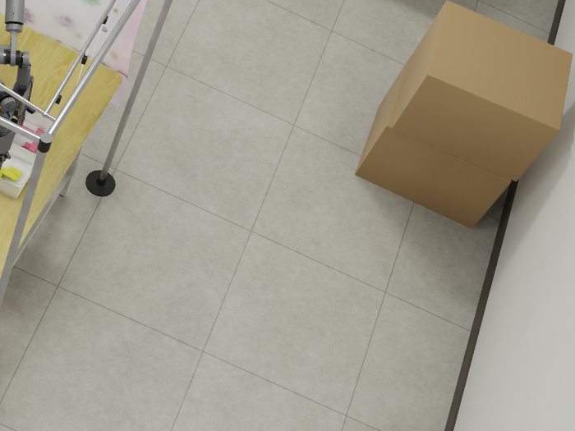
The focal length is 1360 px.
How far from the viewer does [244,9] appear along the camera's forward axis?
6106 millimetres

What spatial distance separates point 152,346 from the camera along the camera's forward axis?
5.080 m

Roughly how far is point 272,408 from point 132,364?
0.552 meters

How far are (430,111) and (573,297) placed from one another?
3.707 feet

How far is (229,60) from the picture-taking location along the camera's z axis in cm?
592.5

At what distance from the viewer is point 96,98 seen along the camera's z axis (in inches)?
183.83

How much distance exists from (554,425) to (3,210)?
1849 millimetres

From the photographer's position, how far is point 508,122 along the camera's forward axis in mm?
5301

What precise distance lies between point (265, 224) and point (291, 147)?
0.423 meters

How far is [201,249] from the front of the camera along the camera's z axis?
5.374 m

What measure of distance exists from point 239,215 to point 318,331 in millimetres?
579

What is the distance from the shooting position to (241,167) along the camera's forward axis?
564.5cm

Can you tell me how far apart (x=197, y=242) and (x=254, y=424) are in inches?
30.84

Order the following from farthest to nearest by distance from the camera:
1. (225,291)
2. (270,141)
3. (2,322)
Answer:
(270,141)
(225,291)
(2,322)

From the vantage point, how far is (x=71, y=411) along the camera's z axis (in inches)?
190.64

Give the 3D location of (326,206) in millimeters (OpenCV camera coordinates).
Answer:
(162, -38, 5678)

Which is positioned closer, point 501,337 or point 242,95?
point 501,337

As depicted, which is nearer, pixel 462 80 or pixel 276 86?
pixel 462 80

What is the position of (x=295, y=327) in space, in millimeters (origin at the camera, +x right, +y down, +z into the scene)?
(30, 437, 5323)

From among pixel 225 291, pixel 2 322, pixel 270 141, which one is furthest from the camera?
pixel 270 141

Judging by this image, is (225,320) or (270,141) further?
(270,141)

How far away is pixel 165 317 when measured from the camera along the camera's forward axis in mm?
5164

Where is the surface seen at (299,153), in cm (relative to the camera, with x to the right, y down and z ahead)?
(5.0, -26.1, 577.7)
